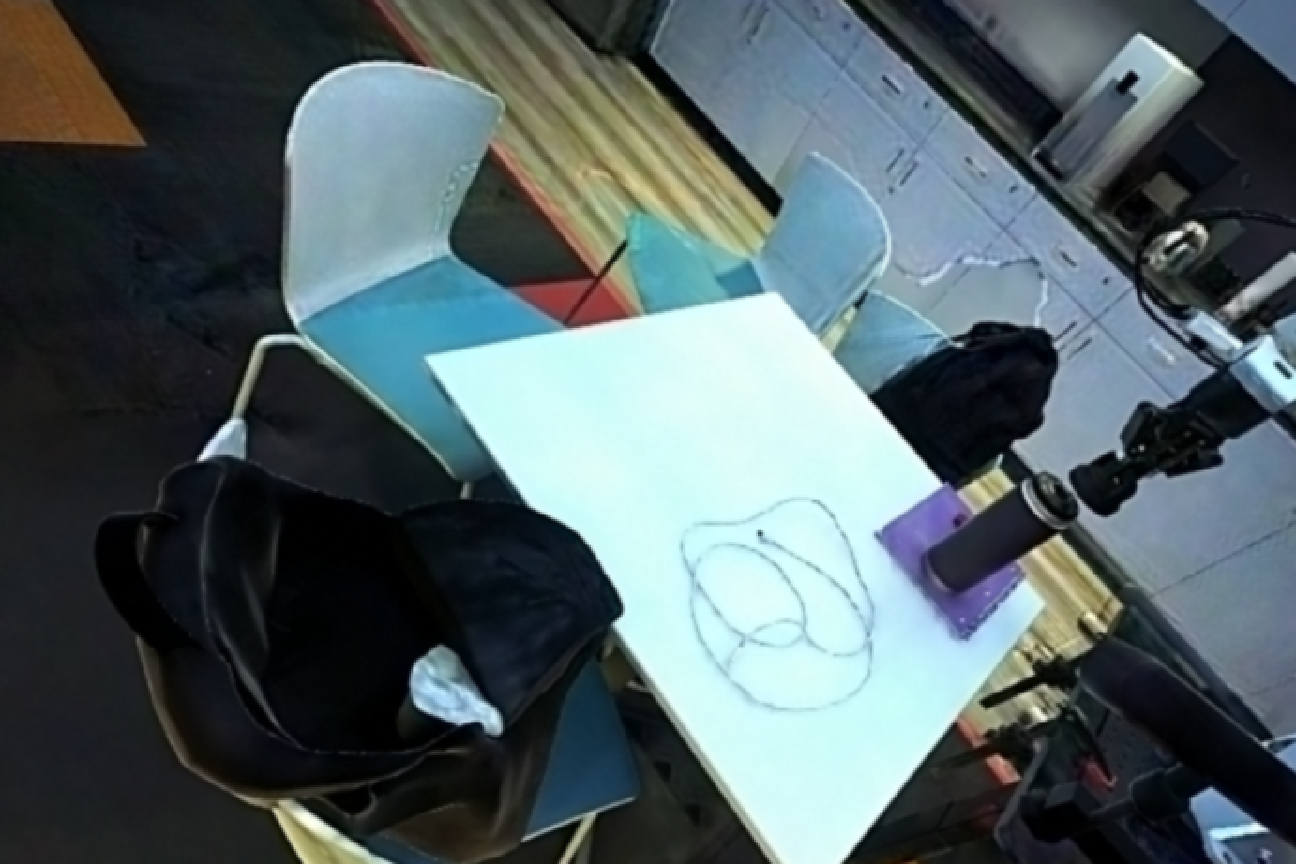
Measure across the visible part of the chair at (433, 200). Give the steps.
Actual span ≈ 57.2 cm
Edge pixels: (390, 419), (458, 79)
Apparent span = sqrt((458 - 390)^2 + (419 - 79)^2) = 347 px
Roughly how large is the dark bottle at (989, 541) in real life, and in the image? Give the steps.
Actual span ≈ 20.5 cm
Edge pixels: (928, 582), (1042, 506)
Apparent span = sqrt((1042 - 928)^2 + (582 - 506)^2) = 137 px
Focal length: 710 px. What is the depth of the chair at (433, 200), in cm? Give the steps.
Depth = focal length * actual span / apparent span = 710 * 57.2 / 347 = 117.0 cm
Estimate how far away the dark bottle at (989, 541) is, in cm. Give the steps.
Depth = focal length * actual span / apparent span = 710 * 20.5 / 137 = 106.2 cm
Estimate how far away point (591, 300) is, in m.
2.335
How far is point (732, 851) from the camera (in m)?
1.505
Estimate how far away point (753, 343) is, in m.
1.239
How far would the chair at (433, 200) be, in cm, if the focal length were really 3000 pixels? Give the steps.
Depth = focal length * actual span / apparent span = 3000 * 57.2 / 347 = 494.5 cm
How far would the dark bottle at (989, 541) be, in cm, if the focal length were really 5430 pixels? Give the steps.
Depth = focal length * actual span / apparent span = 5430 * 20.5 / 137 = 812.5 cm
